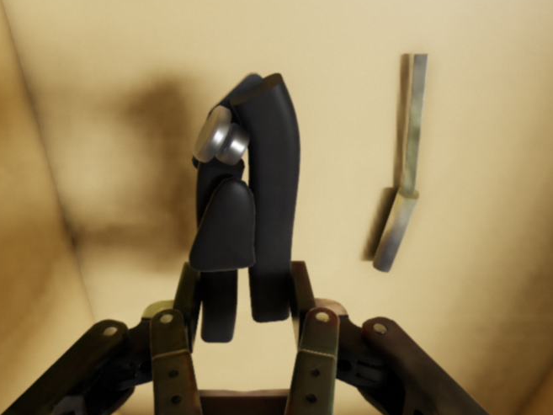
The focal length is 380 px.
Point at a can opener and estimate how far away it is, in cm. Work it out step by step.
Location: (224, 231)
Edge pixels: (196, 206), (295, 209)
Apparent size = sqrt((295 - 196)**2 + (209 - 206)**2) = 99 px
Actual size ~ 3.8 cm
Depth = focal length * actual size / apparent size = 380 * 3.8 / 99 = 14.6 cm
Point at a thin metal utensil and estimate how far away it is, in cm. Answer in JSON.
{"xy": [389, 246], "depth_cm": 22.4}
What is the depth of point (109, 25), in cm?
17.6
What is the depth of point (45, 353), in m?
0.212
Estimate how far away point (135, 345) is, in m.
0.134
